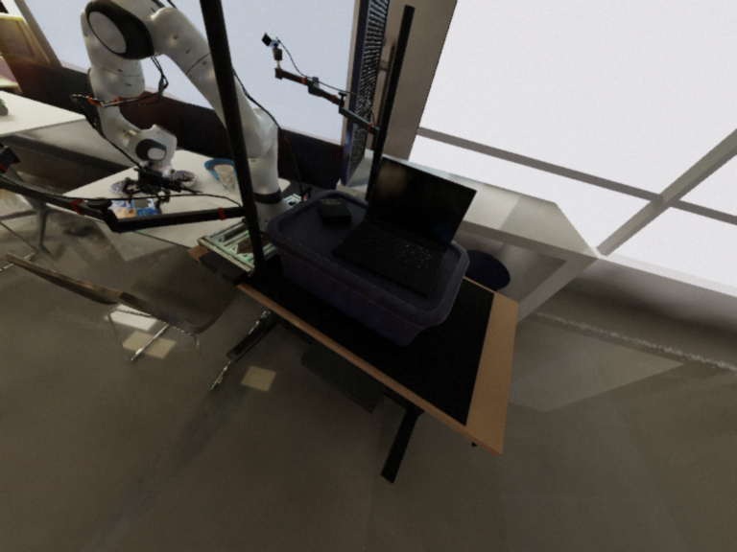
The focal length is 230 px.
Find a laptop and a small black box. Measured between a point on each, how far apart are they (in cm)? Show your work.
Laptop: at (399, 239), depth: about 78.0 cm
Small black box: at (332, 215), depth: about 76.8 cm
Offset across the image: about 23.6 cm
Depth offset = 78.0 - 76.8 = 1.2 cm
Straight-line distance = sqrt(offset across the image^2 + depth offset^2) = sqrt(23.6^2 + 1.2^2) = 23.6 cm
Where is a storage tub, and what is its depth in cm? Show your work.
Position in the image: (324, 285)
Edge pixels: (282, 265), (414, 337)
Span in the image = sqrt((414 - 282)^2 + (337 - 265)^2) = 150 px
Physical span: about 49.9 cm
Depth = focal length * physical span / span in the image = 230 * 49.9 / 150 = 76.5 cm
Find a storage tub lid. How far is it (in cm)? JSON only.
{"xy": [297, 237], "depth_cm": 72.2}
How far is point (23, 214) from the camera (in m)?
1.702
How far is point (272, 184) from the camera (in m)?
0.875
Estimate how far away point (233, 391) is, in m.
1.310
